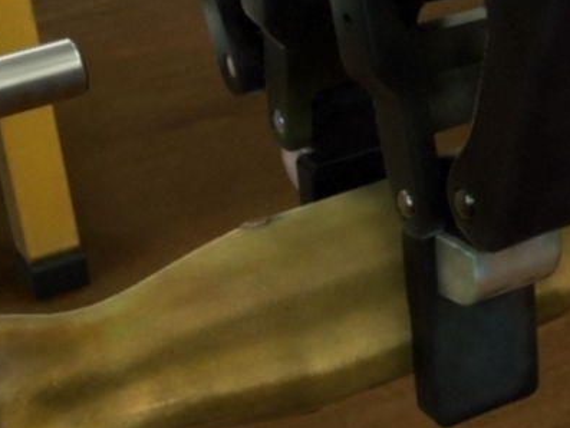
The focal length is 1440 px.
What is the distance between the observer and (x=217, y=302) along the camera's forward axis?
0.781ft

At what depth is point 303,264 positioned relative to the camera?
0.242m

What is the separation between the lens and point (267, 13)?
0.819ft

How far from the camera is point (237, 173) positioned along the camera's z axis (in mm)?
2261

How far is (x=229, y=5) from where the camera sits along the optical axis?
0.915ft

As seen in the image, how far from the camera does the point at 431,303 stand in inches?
9.44

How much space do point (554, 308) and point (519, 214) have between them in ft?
0.204

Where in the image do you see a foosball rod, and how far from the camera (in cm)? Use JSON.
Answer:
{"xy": [198, 349], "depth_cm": 23.6}

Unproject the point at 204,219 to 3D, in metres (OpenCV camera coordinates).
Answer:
(-0.119, 0.007, 2.130)

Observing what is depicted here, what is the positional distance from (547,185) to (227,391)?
6.7cm

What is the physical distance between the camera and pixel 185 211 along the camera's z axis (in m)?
2.158

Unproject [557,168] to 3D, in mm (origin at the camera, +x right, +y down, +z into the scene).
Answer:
(38, -6, 203)

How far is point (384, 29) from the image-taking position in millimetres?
218
